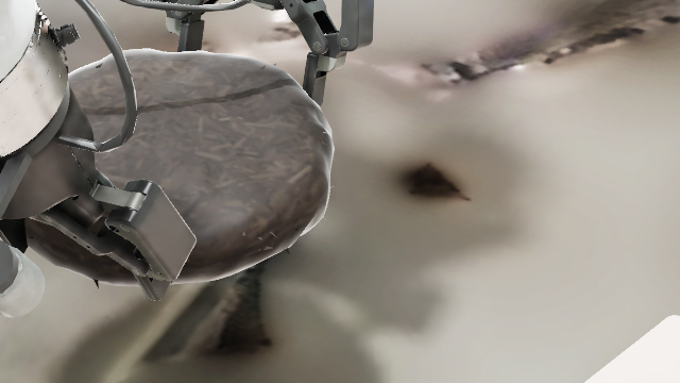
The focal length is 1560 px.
Guess how far the spot at (302, 136) is from the lens. I need it in mm. Estimated at 948 millimetres.
Guess how far the spot at (101, 251) is from the lens. I need it in mm. Estimated at 826 millimetres.
Guess how far the spot at (20, 133) is from the lens. I need it in mm. Estimated at 724 millimetres.
Guess how far the spot at (179, 17) is from the lens. I need it in mm. Estimated at 1024 millimetres.
Guess how far the spot at (163, 126) is from the lens. I need it in mm. Estimated at 949 millimetres.
Guess how far the spot at (10, 70) is from the lens. I need it in mm. Estimated at 695 millimetres.
